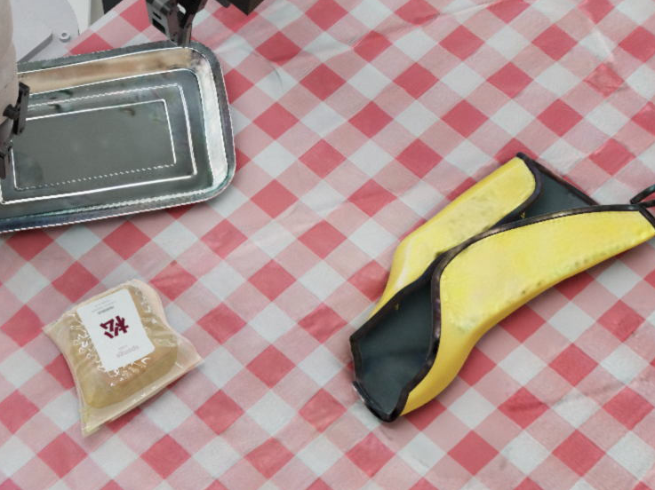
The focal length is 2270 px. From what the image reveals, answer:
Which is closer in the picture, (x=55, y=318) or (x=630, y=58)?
(x=55, y=318)

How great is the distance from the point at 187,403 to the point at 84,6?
1.220 meters

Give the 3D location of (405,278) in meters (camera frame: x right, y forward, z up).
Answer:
(0.066, 1.927, -0.028)

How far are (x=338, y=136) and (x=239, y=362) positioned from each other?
0.811ft

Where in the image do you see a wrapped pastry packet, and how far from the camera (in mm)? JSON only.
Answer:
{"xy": [143, 352], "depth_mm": 1873}

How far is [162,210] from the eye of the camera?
2.005 m

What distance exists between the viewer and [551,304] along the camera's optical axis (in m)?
1.946

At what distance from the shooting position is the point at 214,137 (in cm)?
203.4

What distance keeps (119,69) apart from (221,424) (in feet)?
1.238

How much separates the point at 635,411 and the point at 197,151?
0.458 meters

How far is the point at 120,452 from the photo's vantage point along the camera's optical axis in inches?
73.93

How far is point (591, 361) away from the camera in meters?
1.915

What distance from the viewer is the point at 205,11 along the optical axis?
6.967 feet

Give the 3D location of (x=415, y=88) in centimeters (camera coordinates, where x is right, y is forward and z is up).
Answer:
(8.0, 207.1, 14.3)

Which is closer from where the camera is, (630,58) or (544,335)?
(544,335)

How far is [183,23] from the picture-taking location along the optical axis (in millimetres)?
1978

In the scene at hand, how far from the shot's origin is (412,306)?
1942 mm
